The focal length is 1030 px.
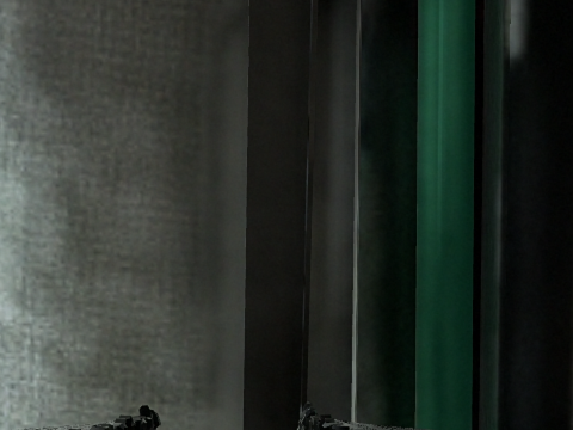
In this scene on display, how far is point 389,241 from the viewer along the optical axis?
0.671 feet

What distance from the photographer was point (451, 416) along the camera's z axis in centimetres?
19.9

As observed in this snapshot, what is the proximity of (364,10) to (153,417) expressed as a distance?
0.277 feet

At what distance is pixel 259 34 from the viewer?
0.20m

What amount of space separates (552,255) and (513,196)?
1.3 cm

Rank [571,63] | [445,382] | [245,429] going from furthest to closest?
[245,429] → [445,382] → [571,63]

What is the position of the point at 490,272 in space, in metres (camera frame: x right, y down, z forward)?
(0.038, 0.011, 0.196)

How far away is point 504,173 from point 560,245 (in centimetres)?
1.6

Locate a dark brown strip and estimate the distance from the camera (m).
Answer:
(272, 178), 0.208 m

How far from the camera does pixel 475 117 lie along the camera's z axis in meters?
0.20

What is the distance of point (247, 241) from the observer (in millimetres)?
210

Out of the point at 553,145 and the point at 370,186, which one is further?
the point at 370,186

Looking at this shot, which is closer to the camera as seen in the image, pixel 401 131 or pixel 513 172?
pixel 513 172

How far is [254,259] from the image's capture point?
8.32 inches

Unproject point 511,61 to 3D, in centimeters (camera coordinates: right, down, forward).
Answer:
(3.8, -2.6, 17.6)

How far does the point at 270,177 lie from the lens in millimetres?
208

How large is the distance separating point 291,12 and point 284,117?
2.1 cm

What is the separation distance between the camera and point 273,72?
0.669 ft
